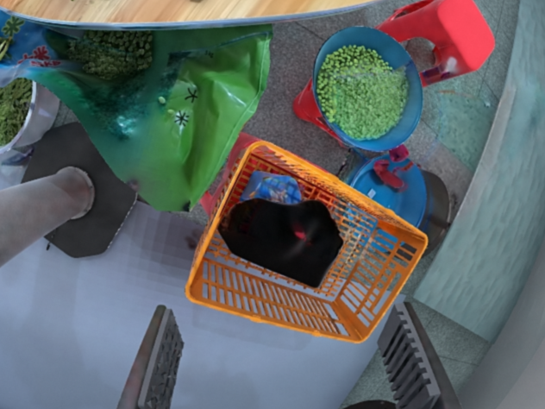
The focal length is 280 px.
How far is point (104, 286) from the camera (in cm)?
114.7
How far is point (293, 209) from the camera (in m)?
0.632
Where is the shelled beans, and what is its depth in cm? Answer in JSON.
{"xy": [374, 102], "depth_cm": 83.3}
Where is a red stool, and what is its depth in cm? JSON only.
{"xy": [441, 21], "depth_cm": 64.6}
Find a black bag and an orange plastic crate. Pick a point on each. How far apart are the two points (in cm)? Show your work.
Black bag: pixel (280, 237), depth ≈ 60.7 cm
Orange plastic crate: pixel (348, 317), depth ≈ 77.3 cm
Difference across the image ≈ 31.2 cm
Depth difference = 77.3 - 60.7 = 16.6 cm
Distance = √(difference across the image² + depth difference²) = √(31.2² + 16.6²) = 35.3 cm
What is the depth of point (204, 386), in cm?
144.0
